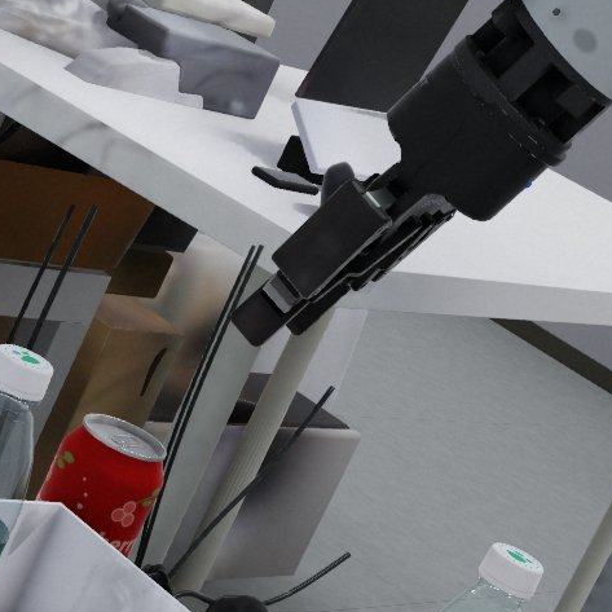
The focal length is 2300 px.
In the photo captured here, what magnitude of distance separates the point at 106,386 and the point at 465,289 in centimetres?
96.3

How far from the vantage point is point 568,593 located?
2804mm

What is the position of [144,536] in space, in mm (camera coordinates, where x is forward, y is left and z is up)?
(1760, 124, -177)

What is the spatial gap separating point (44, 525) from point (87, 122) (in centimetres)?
53.4

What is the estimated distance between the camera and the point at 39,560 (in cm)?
133.2

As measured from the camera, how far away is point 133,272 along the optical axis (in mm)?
2702

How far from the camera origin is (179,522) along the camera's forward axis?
6.059ft

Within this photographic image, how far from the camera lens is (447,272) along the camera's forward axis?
1.843 m

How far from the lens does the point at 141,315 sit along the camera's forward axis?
2811 millimetres

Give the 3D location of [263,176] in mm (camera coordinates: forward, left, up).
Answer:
(1852, 34, 104)

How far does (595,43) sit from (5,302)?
145.1cm

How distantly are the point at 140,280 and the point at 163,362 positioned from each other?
138 mm

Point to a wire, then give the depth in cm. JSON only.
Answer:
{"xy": [31, 343], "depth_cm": 180.1}

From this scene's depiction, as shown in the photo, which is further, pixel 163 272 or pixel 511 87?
pixel 163 272

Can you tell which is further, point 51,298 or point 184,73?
point 184,73

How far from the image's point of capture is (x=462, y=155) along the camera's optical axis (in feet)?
3.616

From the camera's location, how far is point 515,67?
1091 millimetres

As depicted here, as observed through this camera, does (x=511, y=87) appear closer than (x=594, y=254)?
Yes
